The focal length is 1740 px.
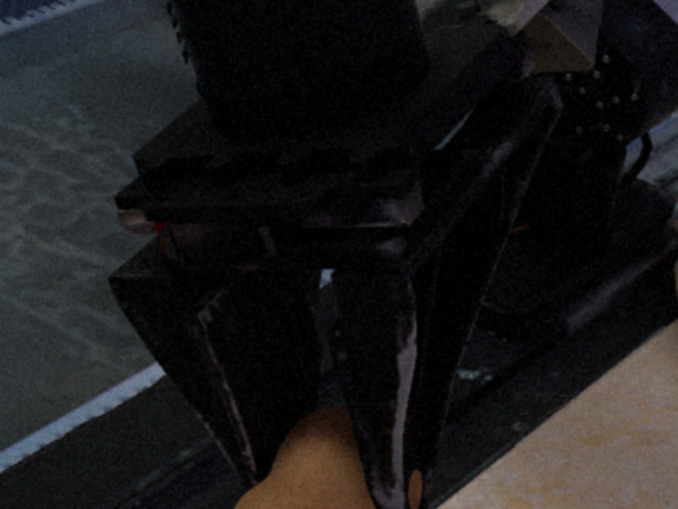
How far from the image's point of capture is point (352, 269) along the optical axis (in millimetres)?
391

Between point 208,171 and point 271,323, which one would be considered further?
point 271,323

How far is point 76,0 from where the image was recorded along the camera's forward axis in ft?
4.258

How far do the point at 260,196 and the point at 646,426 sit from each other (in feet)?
1.775

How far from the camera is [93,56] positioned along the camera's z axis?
1291 mm

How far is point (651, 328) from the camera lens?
0.988m

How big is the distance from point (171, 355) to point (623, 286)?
0.640m

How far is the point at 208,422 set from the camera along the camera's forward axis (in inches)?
17.09

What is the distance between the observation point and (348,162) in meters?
0.392

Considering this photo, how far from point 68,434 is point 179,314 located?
0.416m

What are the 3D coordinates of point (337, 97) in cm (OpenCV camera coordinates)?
(0.0, -3.6, 40.3)

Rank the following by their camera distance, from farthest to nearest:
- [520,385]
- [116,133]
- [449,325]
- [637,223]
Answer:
[116,133] → [637,223] → [520,385] → [449,325]

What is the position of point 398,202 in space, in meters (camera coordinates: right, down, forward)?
(0.013, -0.011, 0.380)

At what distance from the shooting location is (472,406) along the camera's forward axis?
93.5 centimetres

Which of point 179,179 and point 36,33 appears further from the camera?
point 36,33

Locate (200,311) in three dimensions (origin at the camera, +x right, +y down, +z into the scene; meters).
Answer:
(-0.033, 0.014, 0.419)

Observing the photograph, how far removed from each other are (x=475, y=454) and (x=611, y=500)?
0.071 m

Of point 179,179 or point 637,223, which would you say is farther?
point 637,223

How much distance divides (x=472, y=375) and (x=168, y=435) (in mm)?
178

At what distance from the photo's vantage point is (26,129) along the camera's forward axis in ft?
3.859

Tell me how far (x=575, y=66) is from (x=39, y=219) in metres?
0.627

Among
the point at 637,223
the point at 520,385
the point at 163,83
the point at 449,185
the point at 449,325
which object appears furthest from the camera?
the point at 163,83

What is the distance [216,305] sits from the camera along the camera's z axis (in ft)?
1.390
